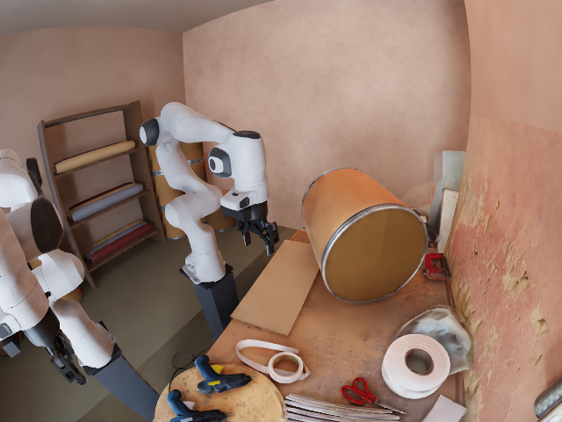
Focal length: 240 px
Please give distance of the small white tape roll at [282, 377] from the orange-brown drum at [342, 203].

~569 mm

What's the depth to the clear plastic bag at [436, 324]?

~640 mm

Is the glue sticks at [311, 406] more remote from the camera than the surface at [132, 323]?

No

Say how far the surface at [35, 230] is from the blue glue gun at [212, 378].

~564 mm

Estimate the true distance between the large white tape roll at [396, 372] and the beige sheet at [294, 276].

~578 mm

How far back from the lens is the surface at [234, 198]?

~578 mm

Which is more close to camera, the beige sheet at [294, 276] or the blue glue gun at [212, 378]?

The blue glue gun

